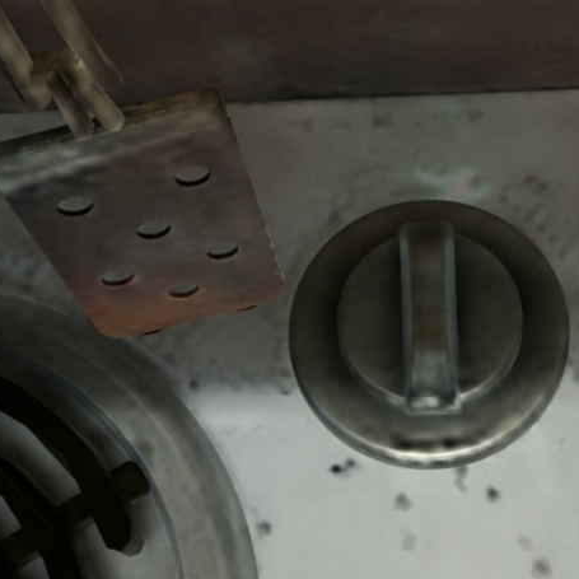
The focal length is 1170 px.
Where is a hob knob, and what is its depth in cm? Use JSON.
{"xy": [424, 316], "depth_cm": 20.7}
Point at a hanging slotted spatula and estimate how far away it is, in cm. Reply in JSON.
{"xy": [120, 178], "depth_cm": 13.7}
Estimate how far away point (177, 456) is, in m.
0.210
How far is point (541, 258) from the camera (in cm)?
22.7
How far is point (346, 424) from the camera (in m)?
0.218
